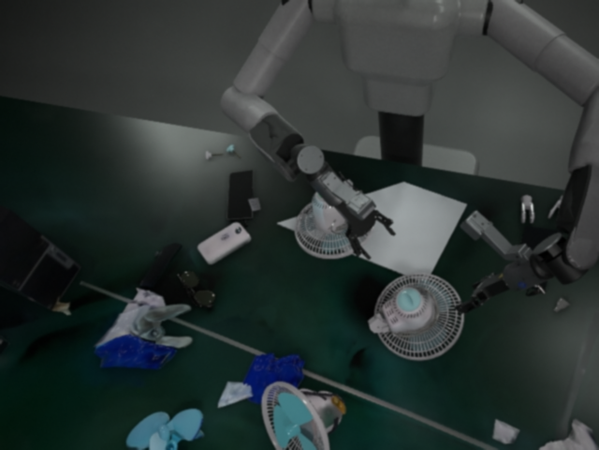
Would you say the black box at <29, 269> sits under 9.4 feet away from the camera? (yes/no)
yes

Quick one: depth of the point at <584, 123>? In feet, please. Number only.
3.5

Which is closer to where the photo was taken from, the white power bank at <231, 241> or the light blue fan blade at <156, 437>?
light blue fan blade

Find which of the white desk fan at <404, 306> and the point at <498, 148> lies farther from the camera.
point at <498, 148>

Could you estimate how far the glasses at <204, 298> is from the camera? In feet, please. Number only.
5.0

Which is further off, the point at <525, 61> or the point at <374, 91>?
point at <374, 91>

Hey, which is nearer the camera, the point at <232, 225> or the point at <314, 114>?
point at <232, 225>

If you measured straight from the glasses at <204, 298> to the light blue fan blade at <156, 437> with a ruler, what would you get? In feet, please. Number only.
1.2

